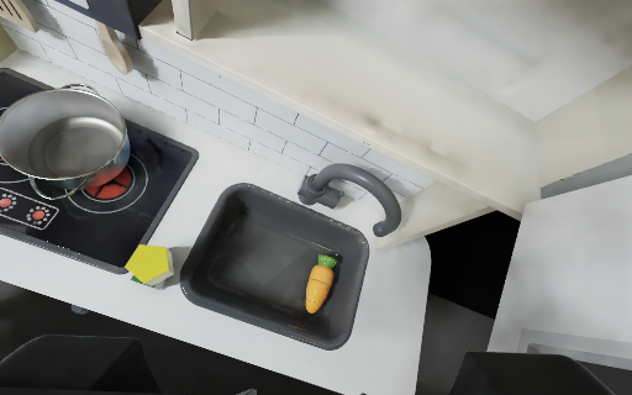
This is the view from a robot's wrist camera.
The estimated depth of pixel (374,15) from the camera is 8.7 in.
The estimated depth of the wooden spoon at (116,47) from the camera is 11.8 in.
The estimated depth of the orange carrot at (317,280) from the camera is 17.3 in.
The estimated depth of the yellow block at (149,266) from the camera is 11.3 in.
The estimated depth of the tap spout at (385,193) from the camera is 13.0 in.
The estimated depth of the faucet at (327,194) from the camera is 16.5 in.
